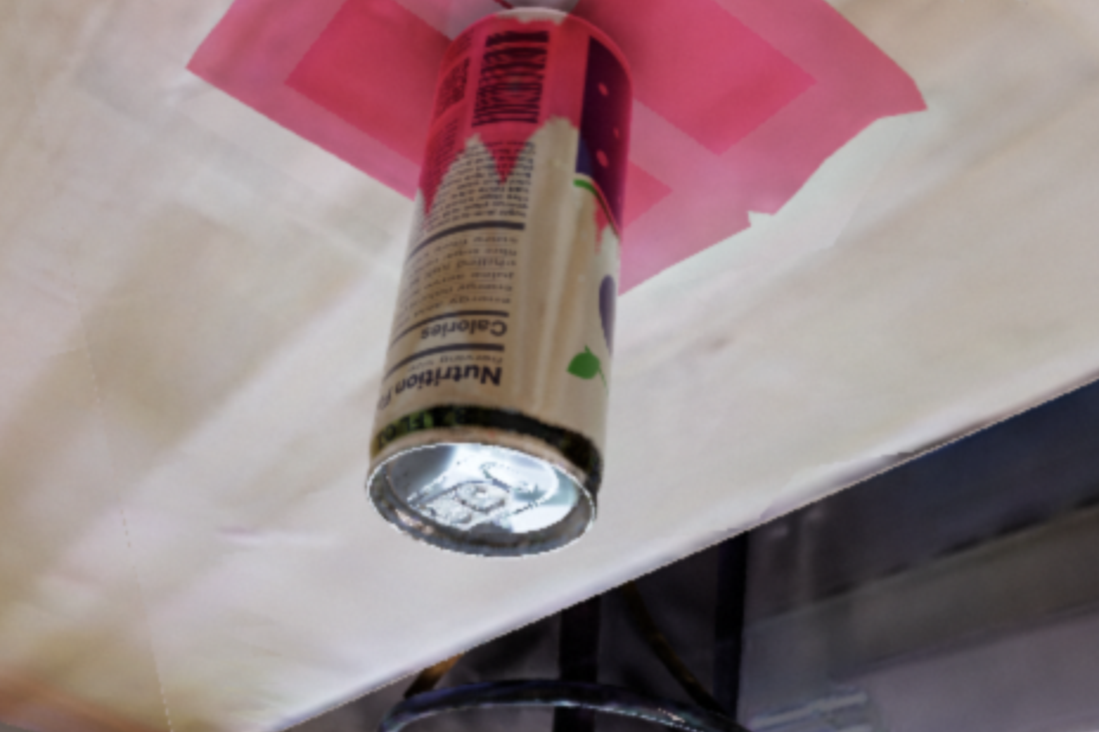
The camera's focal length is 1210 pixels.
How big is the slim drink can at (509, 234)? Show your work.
Actual span ≈ 13.8 cm
Endpoints: (476, 556), (533, 7)
Span in the image = √((533 − 476)² + (556 − 7)²) = 552 px
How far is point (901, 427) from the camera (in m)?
0.462
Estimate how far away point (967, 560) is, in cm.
107.3
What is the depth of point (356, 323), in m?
0.445
